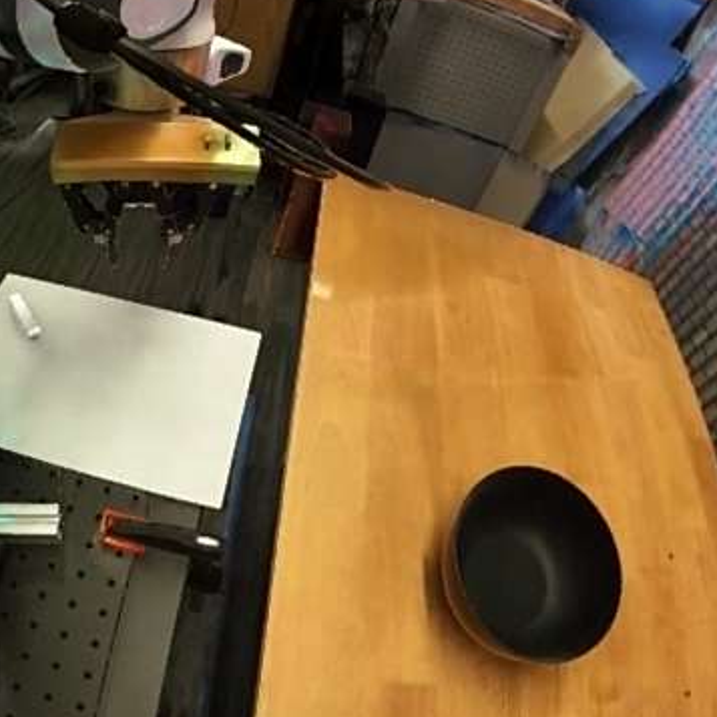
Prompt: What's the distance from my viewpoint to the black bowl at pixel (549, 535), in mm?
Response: ~476 mm

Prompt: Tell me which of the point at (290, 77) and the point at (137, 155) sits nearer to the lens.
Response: the point at (137, 155)

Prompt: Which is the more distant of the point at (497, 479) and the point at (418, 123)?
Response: the point at (418, 123)

